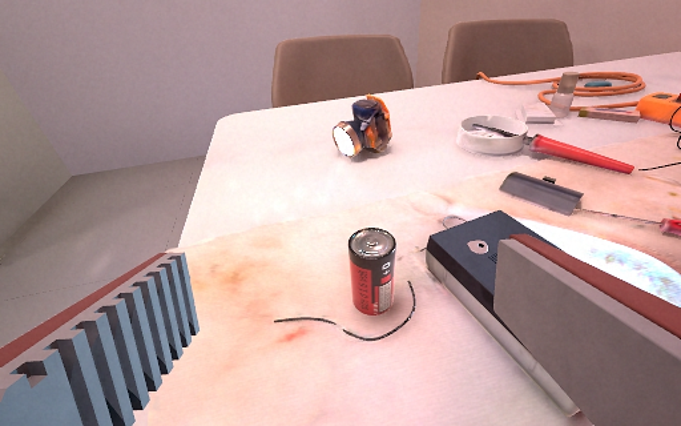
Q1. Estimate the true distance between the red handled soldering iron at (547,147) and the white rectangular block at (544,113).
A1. 141 millimetres

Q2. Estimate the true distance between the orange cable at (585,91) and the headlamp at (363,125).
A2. 467 millimetres

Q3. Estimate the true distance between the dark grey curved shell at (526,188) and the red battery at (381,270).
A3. 221 millimetres

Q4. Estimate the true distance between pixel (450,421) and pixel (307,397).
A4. 80 millimetres

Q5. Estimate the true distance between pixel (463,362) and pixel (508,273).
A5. 155 millimetres

